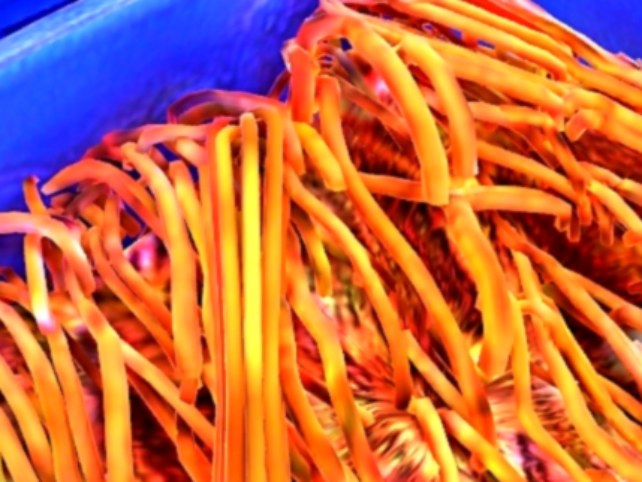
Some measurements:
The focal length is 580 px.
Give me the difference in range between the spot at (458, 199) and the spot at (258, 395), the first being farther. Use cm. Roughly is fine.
5cm.

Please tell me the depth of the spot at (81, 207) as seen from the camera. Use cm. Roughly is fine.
20cm.

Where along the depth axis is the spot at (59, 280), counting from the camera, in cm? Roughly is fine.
18cm.

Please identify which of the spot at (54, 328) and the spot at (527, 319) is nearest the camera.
The spot at (54, 328).

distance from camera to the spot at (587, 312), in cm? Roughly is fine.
19cm.

